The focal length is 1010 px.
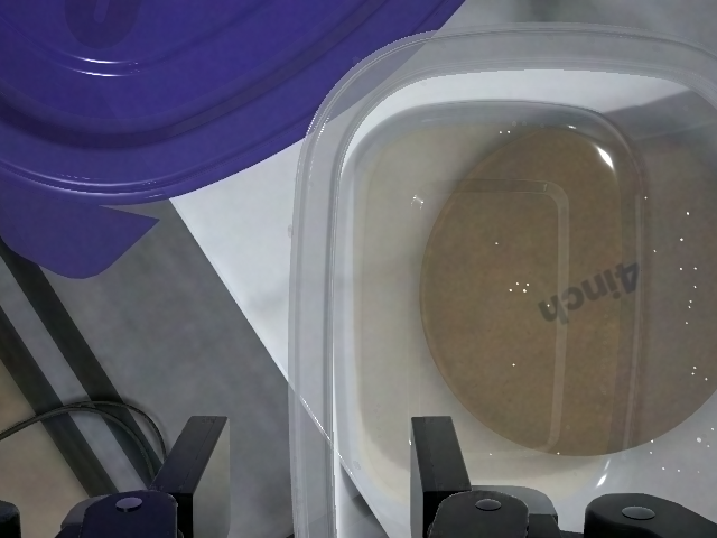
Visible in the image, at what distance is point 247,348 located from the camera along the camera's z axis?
1251mm

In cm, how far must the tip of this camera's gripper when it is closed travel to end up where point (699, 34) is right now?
18.6

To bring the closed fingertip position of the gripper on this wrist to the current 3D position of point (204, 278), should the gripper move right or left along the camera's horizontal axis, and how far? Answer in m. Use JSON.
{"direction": "left", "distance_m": 0.182}

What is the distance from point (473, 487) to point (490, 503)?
20 mm

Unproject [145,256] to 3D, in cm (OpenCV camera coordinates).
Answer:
(-25.8, -1.6, 122.2)

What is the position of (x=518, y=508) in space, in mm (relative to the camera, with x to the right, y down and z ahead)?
(21, 32, 132)

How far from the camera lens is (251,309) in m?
0.296

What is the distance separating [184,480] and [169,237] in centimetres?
109.5

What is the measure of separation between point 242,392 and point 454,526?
3.773ft

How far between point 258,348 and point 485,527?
1.136 metres

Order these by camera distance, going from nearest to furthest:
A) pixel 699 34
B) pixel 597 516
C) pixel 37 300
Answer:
1. pixel 597 516
2. pixel 699 34
3. pixel 37 300

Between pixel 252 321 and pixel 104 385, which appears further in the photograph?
pixel 104 385

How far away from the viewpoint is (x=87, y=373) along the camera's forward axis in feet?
4.071

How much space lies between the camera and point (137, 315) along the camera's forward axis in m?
1.234

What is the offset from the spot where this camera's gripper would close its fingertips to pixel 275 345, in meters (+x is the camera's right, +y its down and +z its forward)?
(-0.019, -0.012, 0.118)

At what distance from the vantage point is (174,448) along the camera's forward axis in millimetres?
160

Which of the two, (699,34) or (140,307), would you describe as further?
(140,307)

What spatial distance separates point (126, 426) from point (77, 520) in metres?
1.146

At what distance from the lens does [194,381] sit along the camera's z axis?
125.3 cm

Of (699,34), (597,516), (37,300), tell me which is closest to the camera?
(597,516)

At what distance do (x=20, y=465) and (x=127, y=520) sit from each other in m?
1.213

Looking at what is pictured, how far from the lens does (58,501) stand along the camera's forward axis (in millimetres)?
1271

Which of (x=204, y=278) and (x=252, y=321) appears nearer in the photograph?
(x=252, y=321)

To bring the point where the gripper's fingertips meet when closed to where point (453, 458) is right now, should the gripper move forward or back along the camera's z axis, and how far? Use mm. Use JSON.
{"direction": "back", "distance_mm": 24}

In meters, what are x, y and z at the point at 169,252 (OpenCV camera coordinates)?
(-0.229, -0.020, 1.224)

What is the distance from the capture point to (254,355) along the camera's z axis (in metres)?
1.254

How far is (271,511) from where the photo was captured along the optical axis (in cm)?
128.9
